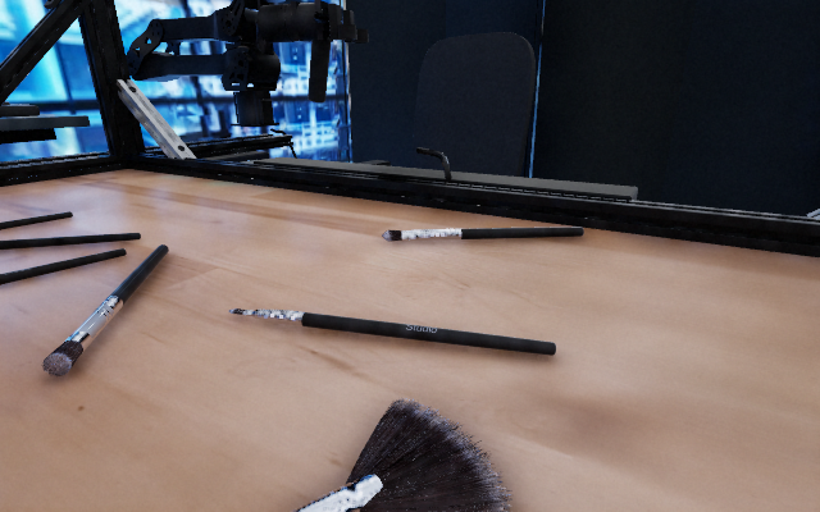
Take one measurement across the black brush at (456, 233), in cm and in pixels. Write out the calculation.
Actual span ~ 13.7 cm
Opposite edges: (382, 235), (584, 231)
Span in the image = sqrt((584 - 382)**2 + (235 - 231)**2) = 202 px
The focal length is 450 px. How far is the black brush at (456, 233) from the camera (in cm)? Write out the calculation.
Depth = focal length * actual span / span in the image = 450 * 13.7 / 202 = 30.5 cm
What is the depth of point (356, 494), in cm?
10.5
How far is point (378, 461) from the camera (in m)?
0.115
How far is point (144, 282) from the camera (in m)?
0.245
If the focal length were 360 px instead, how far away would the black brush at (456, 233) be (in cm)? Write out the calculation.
Depth = focal length * actual span / span in the image = 360 * 13.7 / 202 = 24.4 cm
